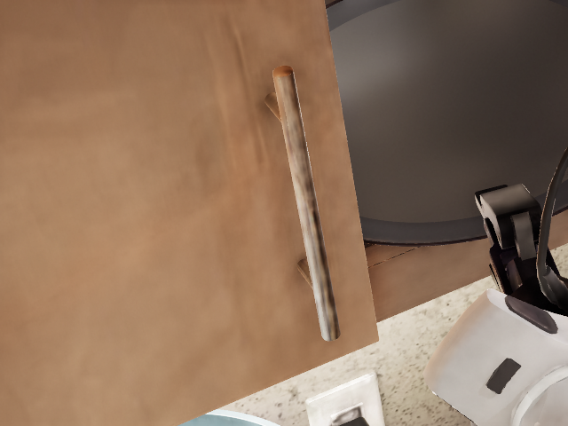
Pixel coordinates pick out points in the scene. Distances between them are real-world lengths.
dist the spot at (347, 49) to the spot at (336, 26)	3.2 cm.
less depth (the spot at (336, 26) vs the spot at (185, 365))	The spot at (185, 365).
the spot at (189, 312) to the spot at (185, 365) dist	4.1 cm.
